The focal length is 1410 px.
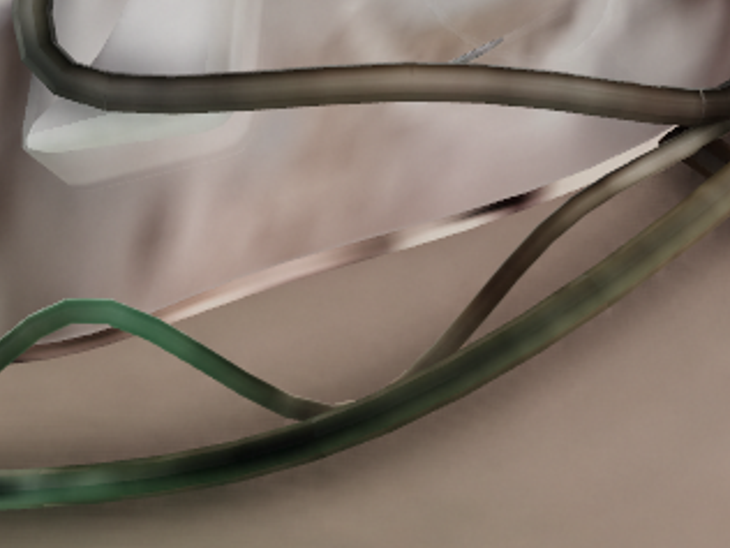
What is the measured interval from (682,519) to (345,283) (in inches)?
2.67

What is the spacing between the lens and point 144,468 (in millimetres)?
225

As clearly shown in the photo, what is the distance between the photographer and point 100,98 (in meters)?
0.218

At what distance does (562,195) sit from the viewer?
24.6 cm

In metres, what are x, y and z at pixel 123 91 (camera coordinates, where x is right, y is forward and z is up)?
(-0.038, 0.218, 0.028)

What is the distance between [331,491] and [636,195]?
0.072 meters

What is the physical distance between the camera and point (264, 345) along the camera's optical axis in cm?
24.5

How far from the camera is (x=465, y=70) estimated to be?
22.2cm

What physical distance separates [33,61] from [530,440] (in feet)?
0.335

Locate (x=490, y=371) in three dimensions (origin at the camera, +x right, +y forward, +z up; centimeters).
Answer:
(1.9, 21.5, -1.5)

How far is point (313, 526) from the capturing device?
9.41 inches

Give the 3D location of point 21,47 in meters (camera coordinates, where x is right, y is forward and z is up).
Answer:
(-0.054, 0.219, 0.036)

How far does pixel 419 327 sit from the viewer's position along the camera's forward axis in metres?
0.244

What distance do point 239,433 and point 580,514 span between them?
0.059m

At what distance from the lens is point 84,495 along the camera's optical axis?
0.745ft

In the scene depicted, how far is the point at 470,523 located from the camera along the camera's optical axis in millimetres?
237
